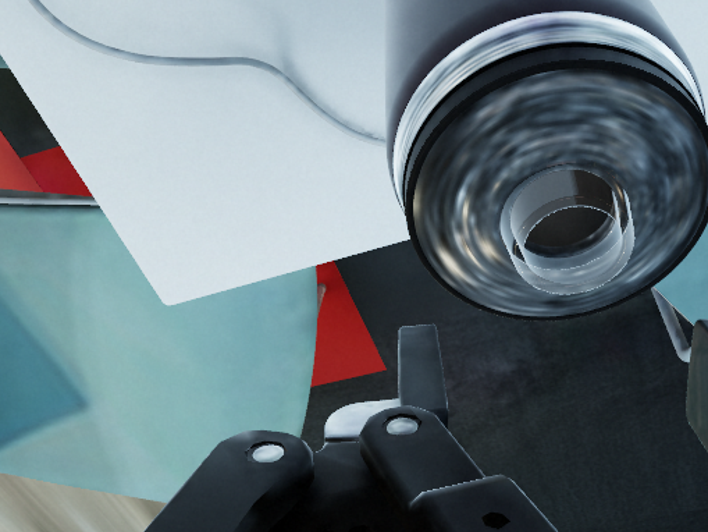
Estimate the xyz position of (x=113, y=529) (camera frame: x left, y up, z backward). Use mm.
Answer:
(535, -586, -1931)

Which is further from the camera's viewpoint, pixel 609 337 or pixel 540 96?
pixel 609 337

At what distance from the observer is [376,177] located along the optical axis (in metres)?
0.465

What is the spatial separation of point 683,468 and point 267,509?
1.845 metres

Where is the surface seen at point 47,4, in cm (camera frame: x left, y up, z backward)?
(14.4, 12.3, -41.1)

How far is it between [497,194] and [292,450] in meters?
0.106

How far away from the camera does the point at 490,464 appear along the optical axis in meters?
1.769

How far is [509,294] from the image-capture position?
0.226 meters

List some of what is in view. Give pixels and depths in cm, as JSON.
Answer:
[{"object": "thin cable", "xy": [180, 60], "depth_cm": 38.3}]

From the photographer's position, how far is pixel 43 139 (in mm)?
1311

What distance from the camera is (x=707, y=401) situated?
0.154 m

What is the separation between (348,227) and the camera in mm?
486

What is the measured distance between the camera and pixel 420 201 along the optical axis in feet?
0.688

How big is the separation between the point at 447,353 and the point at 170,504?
1486mm

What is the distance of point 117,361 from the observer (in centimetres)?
92.8

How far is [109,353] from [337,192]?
0.531 m

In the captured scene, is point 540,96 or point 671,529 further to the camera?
point 671,529

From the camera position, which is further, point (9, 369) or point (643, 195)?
point (9, 369)
